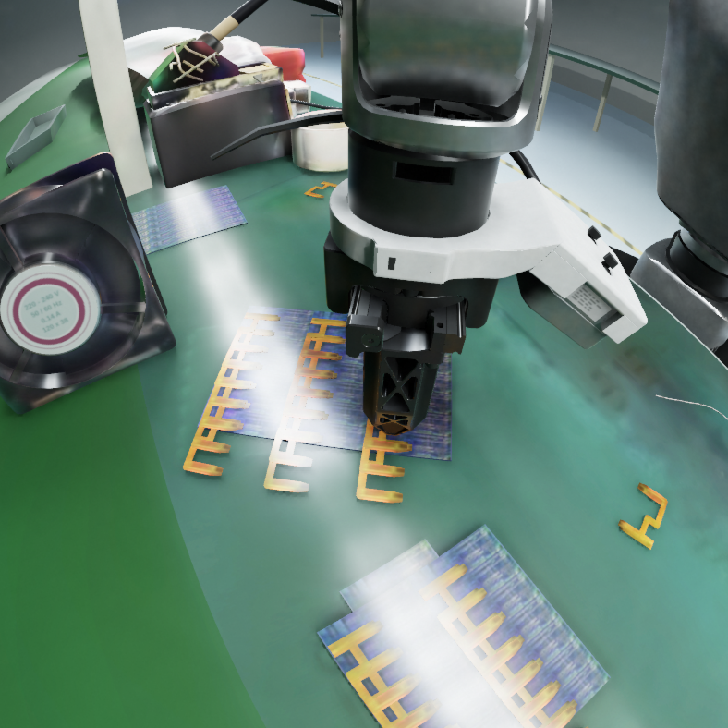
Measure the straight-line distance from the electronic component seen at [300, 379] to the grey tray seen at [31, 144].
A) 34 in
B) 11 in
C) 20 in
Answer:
A
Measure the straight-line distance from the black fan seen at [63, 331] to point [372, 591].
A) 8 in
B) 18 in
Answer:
A
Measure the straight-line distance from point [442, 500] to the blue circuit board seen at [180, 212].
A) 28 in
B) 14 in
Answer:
B
